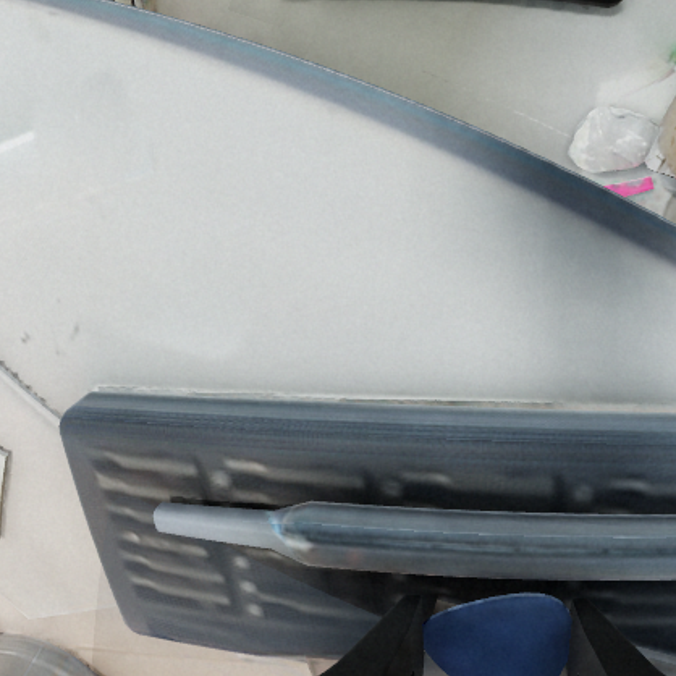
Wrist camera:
### Depth estimate for the blue triangular pick at (508, 655), please.
A) 64 millimetres
B) 102 millimetres
B

### what is distance of point (97, 521) to the camera
A) 67 millimetres
B) 136 millimetres
C) 96 millimetres
D) 47 millimetres
B

### Which object lies further away from the lens, point (377, 600) or point (33, 642)?
A) point (33, 642)
B) point (377, 600)
A

### More than 200 millimetres between the camera and point (625, 494)?
A) Yes
B) No
B

### What is the distance between the grey screwdriver at (303, 523) and the grey rectangular slab at (372, 468), measured point to point? Answer in mm.
16 millimetres.

### Depth comparison between point (23, 500) and point (400, 453): which is farther?
A) point (400, 453)
B) point (23, 500)
B

